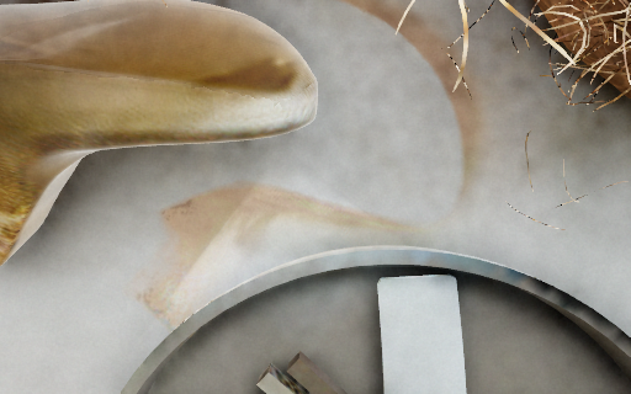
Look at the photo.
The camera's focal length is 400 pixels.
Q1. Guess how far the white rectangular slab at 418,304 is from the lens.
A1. 0.148 m

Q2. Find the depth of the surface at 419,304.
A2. 0.148 m

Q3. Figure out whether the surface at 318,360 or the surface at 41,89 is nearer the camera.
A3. the surface at 41,89

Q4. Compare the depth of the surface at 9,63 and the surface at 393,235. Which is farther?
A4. the surface at 393,235

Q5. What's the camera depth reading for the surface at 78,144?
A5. 0.095 m

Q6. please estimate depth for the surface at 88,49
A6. 0.093 m

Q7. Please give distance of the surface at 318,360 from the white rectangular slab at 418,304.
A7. 0.046 m

